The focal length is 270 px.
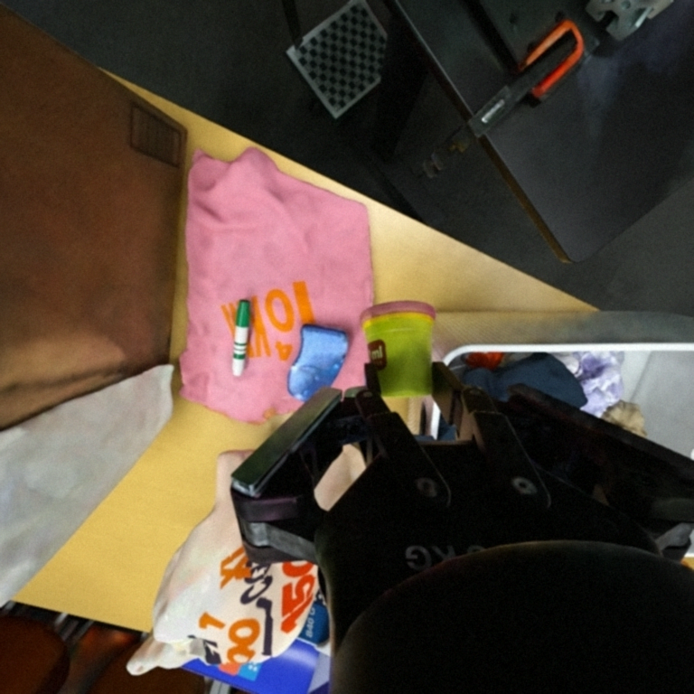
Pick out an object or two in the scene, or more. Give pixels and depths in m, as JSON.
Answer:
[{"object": "blue sponge", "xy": [308, 368], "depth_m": 0.390}, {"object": "green marker", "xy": [239, 337], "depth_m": 0.391}, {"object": "white cloth", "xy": [78, 436], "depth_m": 0.274}]

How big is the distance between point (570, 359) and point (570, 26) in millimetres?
282

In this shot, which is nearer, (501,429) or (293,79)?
(501,429)

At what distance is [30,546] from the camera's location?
25.7 centimetres

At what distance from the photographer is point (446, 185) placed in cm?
98.2

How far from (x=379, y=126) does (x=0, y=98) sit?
713mm

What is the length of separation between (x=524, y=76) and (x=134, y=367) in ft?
1.65

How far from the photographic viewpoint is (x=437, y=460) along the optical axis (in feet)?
0.29

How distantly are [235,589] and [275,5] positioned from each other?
1.40m

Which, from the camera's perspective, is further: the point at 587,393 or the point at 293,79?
the point at 293,79

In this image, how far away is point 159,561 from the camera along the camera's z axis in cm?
64.9

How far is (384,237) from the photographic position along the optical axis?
362 millimetres

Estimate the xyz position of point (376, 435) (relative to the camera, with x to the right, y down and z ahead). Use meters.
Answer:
(0.010, 0.031, 0.095)

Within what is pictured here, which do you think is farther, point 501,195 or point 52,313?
point 501,195

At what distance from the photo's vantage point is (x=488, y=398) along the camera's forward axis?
119mm

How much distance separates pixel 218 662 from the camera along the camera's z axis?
0.28m

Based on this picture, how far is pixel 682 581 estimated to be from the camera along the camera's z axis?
3.5 cm

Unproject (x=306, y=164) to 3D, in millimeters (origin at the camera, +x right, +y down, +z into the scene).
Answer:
(-146, -659, 969)
